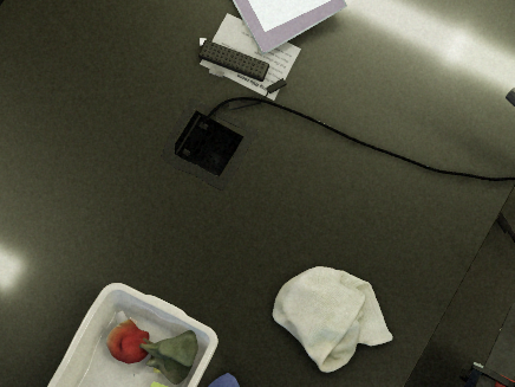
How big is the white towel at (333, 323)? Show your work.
True span ≈ 20.1 cm
Endpoints: (306, 271), (351, 356)
Span in pixels = √((351 - 306)² + (356 - 271)²) = 96 px
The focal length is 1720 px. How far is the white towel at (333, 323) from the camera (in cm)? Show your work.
Distance from the camera = focal length × true span / span in pixels = 1720 × 20.1 / 96 = 360.1 cm
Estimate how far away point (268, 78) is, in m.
3.839
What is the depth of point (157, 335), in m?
3.657
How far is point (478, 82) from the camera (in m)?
3.807
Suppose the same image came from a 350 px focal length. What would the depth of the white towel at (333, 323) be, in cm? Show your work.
Distance from the camera = focal length × true span / span in pixels = 350 × 20.1 / 96 = 73.3 cm
